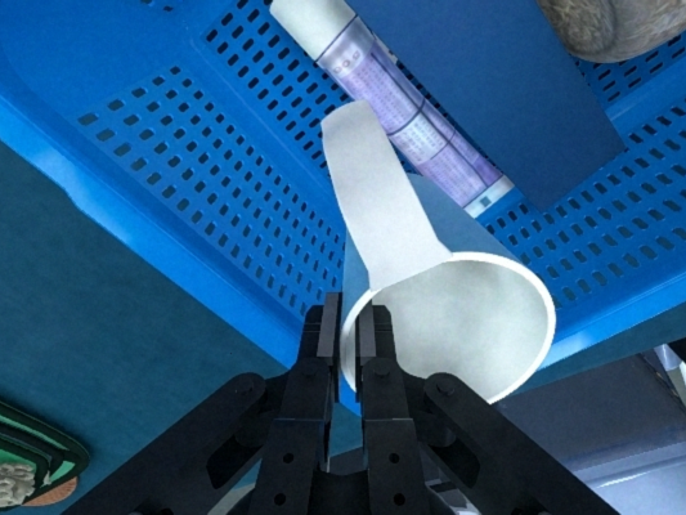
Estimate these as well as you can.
At what distance from the camera does the blue basket located at (x=5, y=48) appear? Use inches. 5.3 inches
Distance of the dark blue box located at (x=516, y=108) from the lens? Use inches. 7.3 inches
What's the range from the camera to point (x=57, y=388)? Use inches. 14.6 inches
Between point (x=381, y=380) and point (x=362, y=10), how much farther out is the latter? Use inches. 1.8 inches
How far off is point (x=380, y=142) from point (x=57, y=388)? Use inches. 15.6 inches
Which is at a greater distance from the camera, point (x=380, y=142) or point (x=227, y=291)? point (x=227, y=291)
